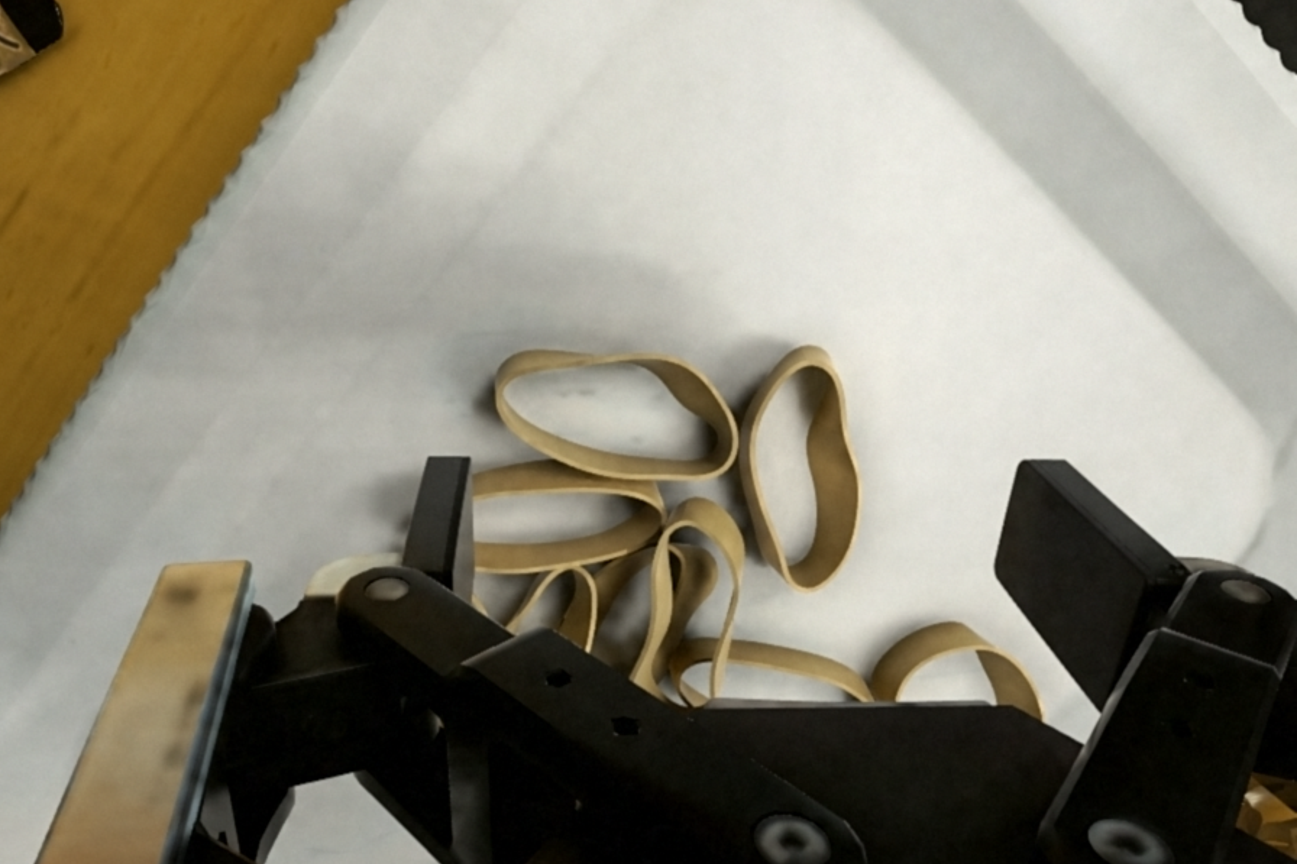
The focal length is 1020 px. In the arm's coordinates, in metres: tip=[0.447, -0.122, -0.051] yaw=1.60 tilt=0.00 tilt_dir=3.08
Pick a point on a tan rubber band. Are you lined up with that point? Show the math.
Tan rubber band: pixel (613, 465)
Where the gripper would land: (697, 393)
Offset right in the image ≈ -0.017 m
Offset up in the image ≈ -0.015 m
Image right, in the arm's axes = (cos(yaw), sin(yaw)) = (cos(1.60), sin(1.60)) = (-0.029, 1.000)
Image up, in the arm's axes = (-sin(yaw), cos(yaw)) = (-1.000, -0.029)
Move = offset right × image right + offset up × image up = -0.017 × (-0.029, 1.000) + (-0.015) × (-1.000, -0.029) = (0.015, -0.017) m
New position = tip + move = (0.447, -0.122) + (0.015, -0.017) = (0.462, -0.139) m
Distance to move = √(0.015² + (-0.017)²) = 0.023 m
Lined up (within 0.02 m)? 0.023 ≥ 0.02, so no
